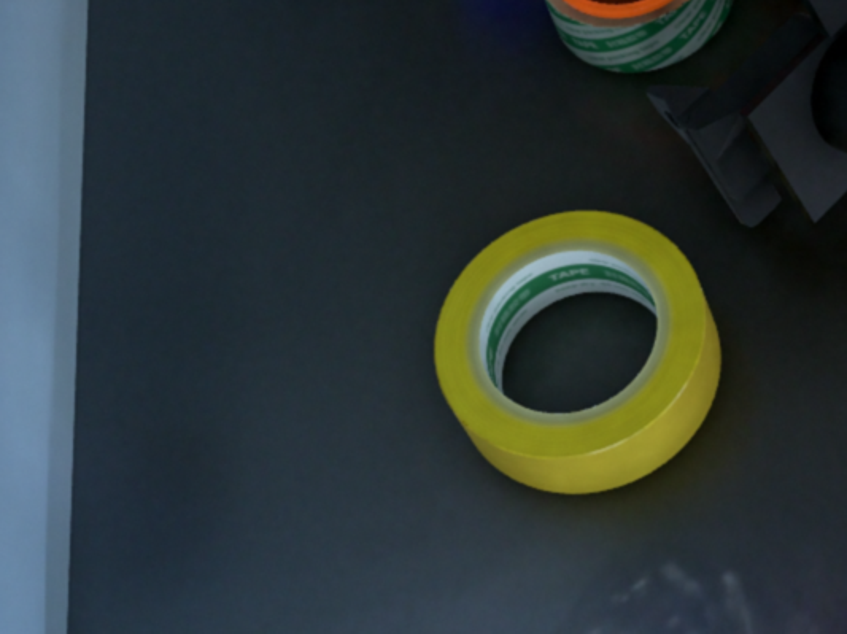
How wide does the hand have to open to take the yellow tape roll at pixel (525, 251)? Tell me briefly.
For the yellow tape roll at pixel (525, 251), the width is 11.6 cm.
